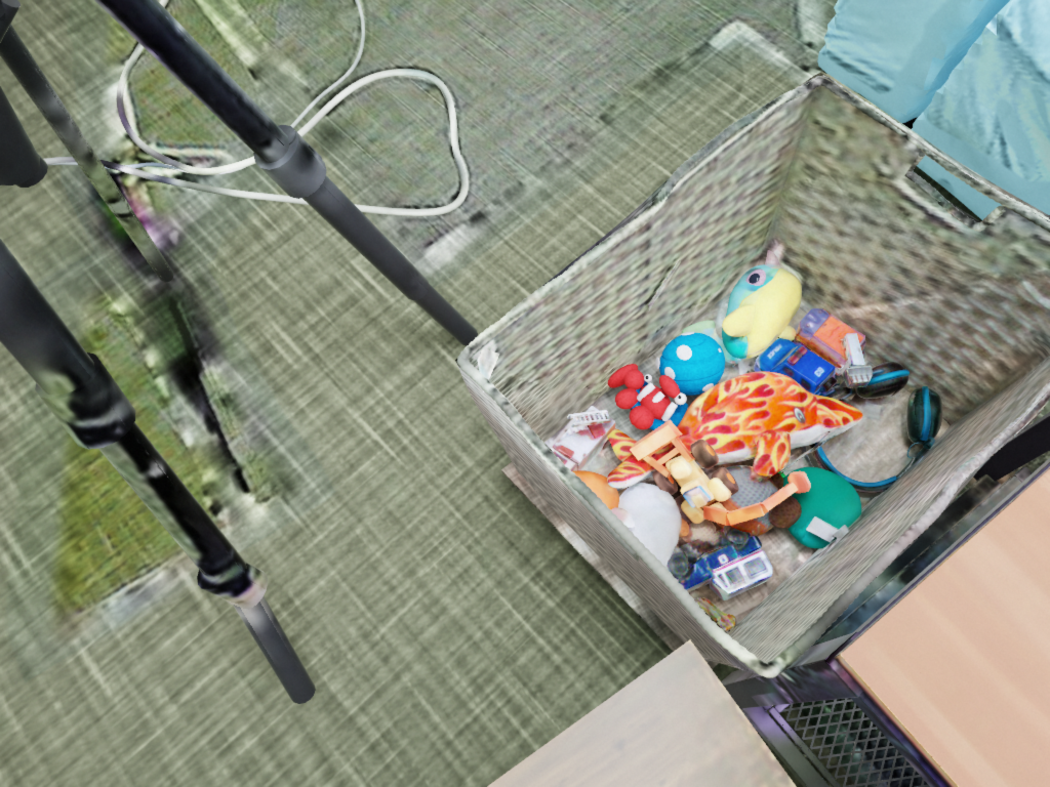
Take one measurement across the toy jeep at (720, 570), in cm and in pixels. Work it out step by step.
True size ~ 7.2 cm
Endpoints: (706, 538), (732, 597)
Apparent size = sqrt((732 - 706)**2 + (597 - 538)**2) = 64 px
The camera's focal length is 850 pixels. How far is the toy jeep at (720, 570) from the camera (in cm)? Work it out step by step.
Distance = focal length * true size / apparent size = 850 * 7.2 / 64 = 95.6 cm
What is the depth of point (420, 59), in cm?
141.3
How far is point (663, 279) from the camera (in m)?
0.979
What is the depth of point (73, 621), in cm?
105.8
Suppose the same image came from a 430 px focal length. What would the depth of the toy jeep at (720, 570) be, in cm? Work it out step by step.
Distance = focal length * true size / apparent size = 430 * 7.2 / 64 = 48.4 cm
